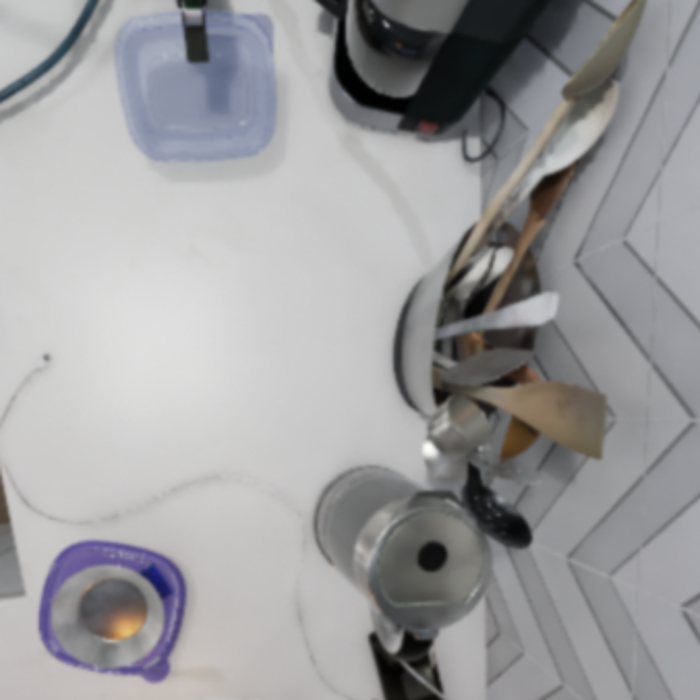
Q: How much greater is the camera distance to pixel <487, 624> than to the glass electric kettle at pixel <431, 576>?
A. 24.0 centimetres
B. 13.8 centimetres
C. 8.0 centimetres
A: A
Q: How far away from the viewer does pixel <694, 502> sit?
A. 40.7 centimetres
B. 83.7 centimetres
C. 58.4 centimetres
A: A
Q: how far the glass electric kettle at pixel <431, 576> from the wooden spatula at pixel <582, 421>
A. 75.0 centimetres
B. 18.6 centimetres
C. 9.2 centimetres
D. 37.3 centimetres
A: B
